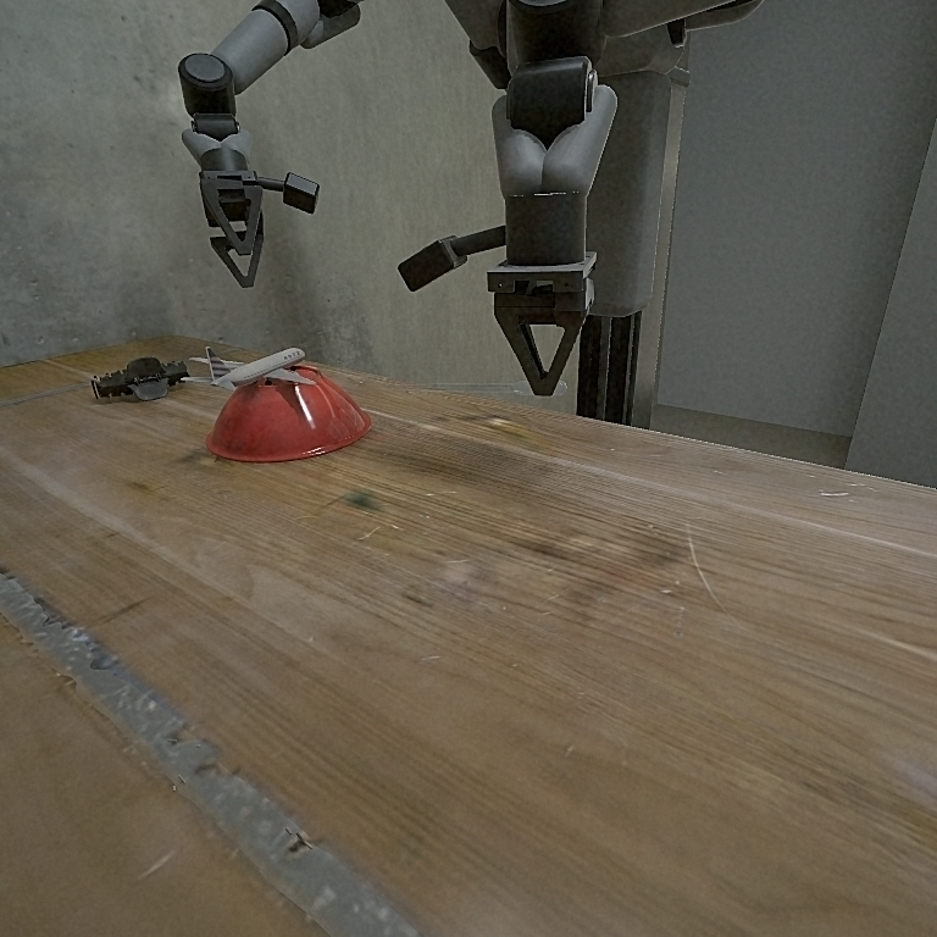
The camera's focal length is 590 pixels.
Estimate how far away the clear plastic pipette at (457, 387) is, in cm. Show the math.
True size ~ 12.5 cm
Opposite edges: (389, 387), (531, 387)
Size in pixels = 531 - 389 = 142 px
Distance = focal length * true size / size in pixels = 590 * 12.5 / 142 = 51.9 cm
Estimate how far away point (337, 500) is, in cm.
45.7
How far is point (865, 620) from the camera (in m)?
0.313
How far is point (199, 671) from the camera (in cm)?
29.4
